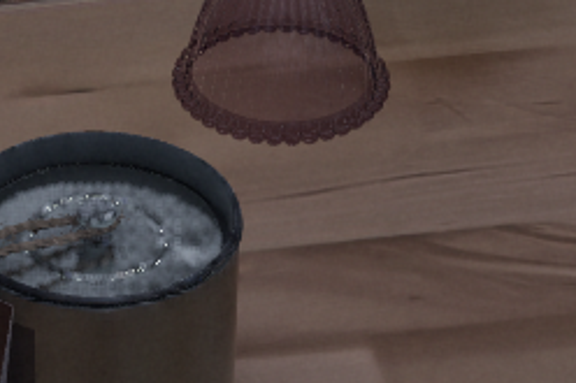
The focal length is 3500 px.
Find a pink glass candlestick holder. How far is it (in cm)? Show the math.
Position in the image: (282, 73)
Edges: (172, 73), (390, 73)
Size in the image = 390 - 172 = 218 px
Real size ~ 6.9 cm
Distance = focal length * real size / size in the image = 3500 * 6.9 / 218 = 110.8 cm
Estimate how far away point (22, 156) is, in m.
0.941
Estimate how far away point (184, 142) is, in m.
1.098
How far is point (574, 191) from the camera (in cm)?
107.2
